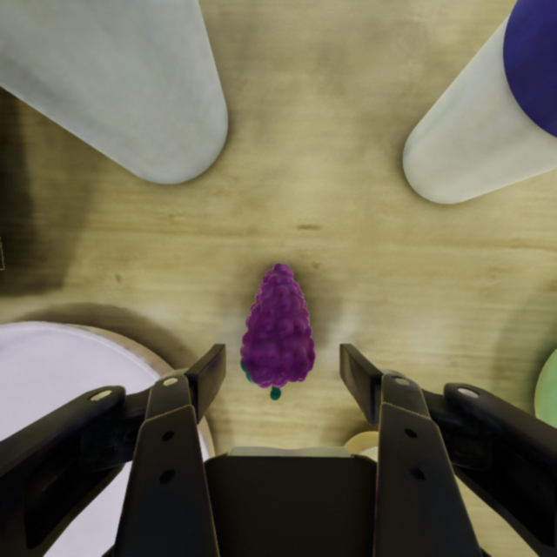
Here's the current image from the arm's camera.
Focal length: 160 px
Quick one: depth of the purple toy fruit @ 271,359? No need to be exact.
Close to 8 cm.
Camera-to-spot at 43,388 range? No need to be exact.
Roughly 13 cm.
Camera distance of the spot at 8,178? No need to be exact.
13 cm.
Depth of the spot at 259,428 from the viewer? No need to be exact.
It's about 13 cm away.
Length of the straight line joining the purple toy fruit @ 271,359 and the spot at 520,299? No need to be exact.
20 cm
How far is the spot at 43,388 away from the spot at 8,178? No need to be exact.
They're about 17 cm apart.
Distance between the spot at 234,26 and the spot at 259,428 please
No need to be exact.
Roughly 32 cm in a straight line.
